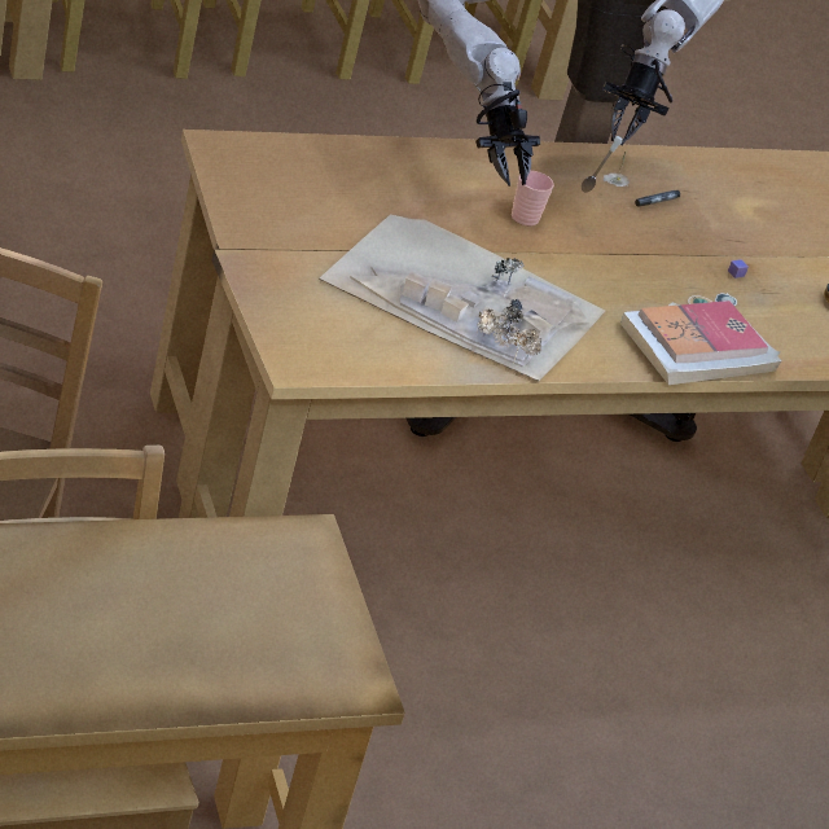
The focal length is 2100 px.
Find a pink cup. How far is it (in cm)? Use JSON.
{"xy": [525, 202], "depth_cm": 465.3}
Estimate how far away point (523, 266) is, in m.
4.448
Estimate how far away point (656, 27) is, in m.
4.475
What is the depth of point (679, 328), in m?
4.421
